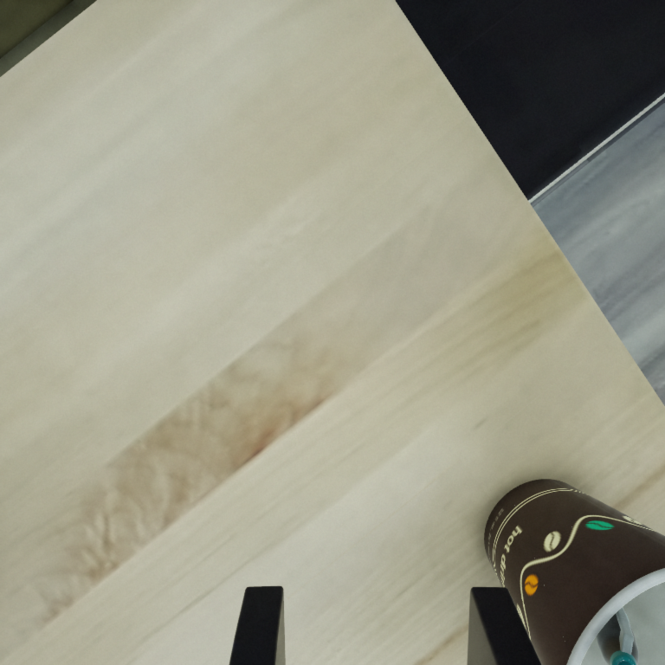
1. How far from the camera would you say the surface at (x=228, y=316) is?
10.9in
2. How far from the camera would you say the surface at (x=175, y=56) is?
10.0in
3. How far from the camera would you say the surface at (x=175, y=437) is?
11.1in
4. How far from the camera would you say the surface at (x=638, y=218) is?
48.3in
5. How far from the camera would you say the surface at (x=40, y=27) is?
15.3in
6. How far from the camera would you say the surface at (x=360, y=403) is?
11.5in
